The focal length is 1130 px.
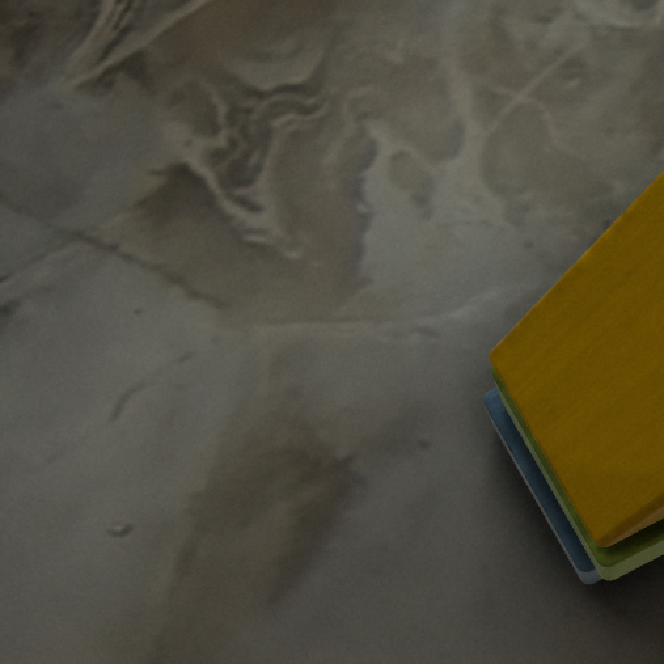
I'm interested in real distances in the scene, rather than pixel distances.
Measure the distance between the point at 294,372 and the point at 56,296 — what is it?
4.7cm

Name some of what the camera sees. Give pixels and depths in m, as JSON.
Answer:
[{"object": "yellow block", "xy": [608, 373], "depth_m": 0.127}]

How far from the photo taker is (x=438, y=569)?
168 mm

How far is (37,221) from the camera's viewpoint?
206mm

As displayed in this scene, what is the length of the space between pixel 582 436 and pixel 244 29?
113 mm

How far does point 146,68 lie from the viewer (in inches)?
8.33

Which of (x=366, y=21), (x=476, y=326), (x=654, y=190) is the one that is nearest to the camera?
(x=654, y=190)

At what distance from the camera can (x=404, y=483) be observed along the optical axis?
0.568 ft

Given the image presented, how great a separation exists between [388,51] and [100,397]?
0.078 m

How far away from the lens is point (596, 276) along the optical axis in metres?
0.127

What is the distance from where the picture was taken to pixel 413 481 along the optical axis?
0.567 feet

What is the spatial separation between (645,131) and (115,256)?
0.301ft

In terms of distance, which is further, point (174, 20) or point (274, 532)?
point (174, 20)

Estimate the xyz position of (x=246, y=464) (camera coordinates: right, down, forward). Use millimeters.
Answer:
(-14, 21, 181)

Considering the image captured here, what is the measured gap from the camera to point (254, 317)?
0.189 m

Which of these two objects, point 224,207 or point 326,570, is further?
point 224,207

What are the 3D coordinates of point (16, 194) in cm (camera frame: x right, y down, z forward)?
(-5.8, -2.5, 21.0)

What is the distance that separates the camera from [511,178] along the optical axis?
0.186 m
